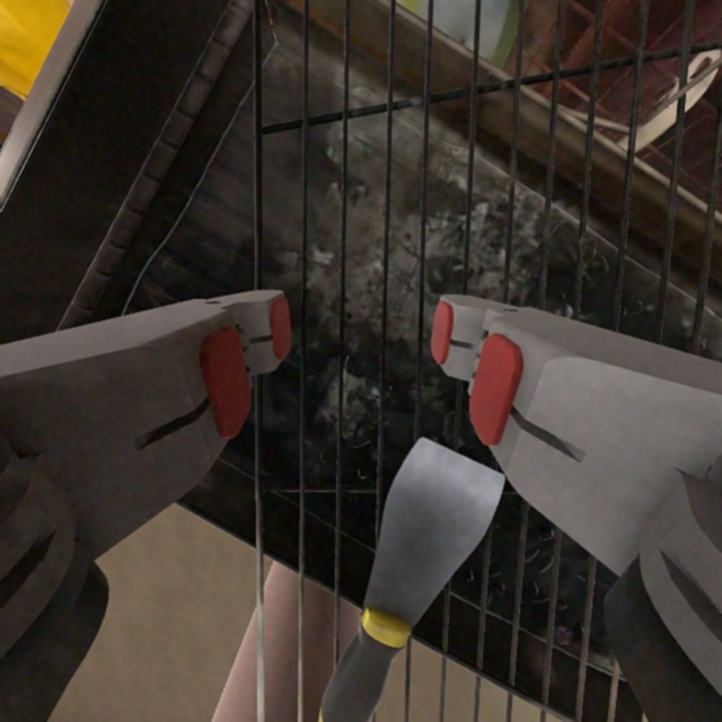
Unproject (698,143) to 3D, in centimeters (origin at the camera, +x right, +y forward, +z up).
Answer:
(86.7, 59.2, 55.7)

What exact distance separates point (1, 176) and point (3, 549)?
0.21 metres

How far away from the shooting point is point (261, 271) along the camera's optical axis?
14.6 cm

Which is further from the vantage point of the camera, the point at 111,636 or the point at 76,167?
the point at 111,636

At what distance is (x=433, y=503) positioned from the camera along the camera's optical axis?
6.11 inches

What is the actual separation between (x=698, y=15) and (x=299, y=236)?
42.44 inches

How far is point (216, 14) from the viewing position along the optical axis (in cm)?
15.6

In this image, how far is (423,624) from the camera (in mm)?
177

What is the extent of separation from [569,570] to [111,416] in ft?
1.19

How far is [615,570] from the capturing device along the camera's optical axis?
43mm

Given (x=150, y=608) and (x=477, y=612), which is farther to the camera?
(x=150, y=608)

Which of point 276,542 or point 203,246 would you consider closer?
point 276,542

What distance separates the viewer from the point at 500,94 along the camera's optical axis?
15.6 centimetres

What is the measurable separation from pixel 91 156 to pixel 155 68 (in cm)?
6.8

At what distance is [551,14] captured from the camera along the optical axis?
620 mm

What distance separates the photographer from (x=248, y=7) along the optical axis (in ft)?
0.52

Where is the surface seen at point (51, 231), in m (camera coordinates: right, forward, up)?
(-0.189, 0.141, 0.079)
